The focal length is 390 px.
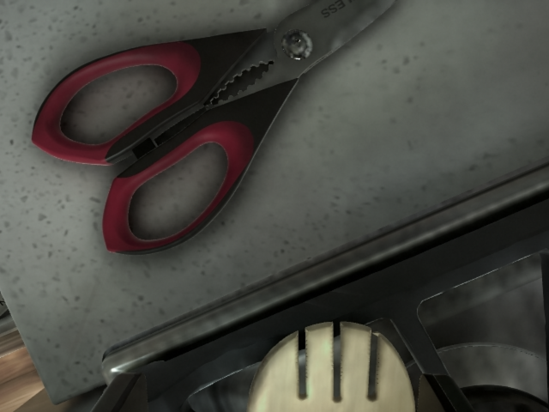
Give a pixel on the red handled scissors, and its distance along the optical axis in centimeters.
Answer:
[195,63], 17.8 centimeters

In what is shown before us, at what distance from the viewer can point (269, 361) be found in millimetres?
135

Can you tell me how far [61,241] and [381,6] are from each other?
0.190 metres

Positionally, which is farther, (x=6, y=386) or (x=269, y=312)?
(x=6, y=386)

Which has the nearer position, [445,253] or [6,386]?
[445,253]

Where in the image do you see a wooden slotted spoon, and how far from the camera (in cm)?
[393,375], 13.4 cm

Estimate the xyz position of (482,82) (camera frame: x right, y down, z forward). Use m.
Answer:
(0.101, -0.060, 0.188)

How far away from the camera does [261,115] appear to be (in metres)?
0.178

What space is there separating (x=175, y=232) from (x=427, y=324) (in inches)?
5.90

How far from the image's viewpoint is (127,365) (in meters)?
0.186

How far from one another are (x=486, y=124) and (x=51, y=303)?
0.757 feet

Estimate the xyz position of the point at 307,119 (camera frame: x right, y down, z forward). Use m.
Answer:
(0.016, -0.042, 0.190)

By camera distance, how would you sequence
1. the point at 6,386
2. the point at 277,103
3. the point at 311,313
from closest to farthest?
1. the point at 311,313
2. the point at 277,103
3. the point at 6,386

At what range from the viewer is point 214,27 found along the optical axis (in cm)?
19.0

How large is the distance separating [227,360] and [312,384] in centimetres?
3.7

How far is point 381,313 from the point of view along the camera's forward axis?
14.7 centimetres

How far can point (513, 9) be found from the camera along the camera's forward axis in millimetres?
187

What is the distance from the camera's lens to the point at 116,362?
185 mm

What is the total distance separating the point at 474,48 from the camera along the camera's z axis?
0.188 meters
